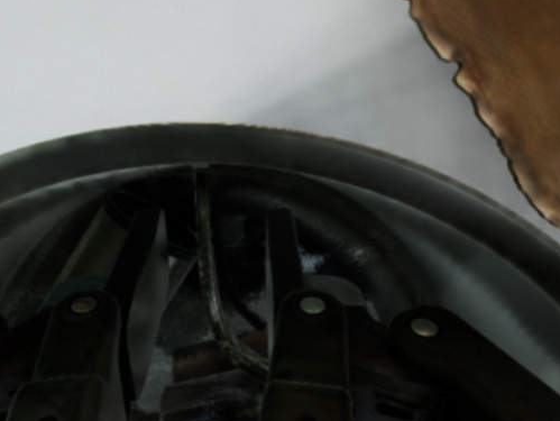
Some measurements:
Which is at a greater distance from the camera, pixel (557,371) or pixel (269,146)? pixel (557,371)
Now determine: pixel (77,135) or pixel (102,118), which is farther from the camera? pixel (102,118)
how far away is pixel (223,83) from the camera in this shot 181 millimetres
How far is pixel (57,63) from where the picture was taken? 176 millimetres
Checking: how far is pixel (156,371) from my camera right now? 190 millimetres
